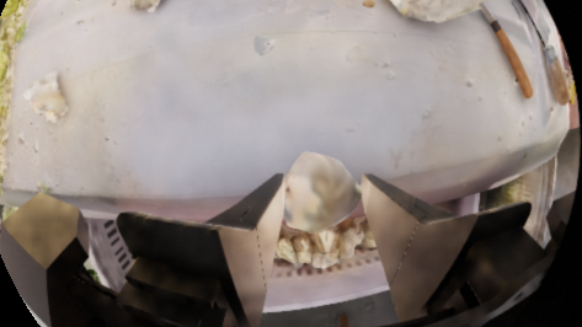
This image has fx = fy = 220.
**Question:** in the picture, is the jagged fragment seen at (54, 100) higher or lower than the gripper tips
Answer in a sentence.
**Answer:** The jagged fragment seen at (54, 100) is higher in the picture.

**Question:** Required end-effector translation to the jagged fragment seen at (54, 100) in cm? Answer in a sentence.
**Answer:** Shift 26 centimeters to the left, 5 centimeters up and 3 centimeters forward.

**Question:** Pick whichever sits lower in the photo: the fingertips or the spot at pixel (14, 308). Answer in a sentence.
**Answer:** In the photo, the spot at pixel (14, 308) appears lower than the fingertips.

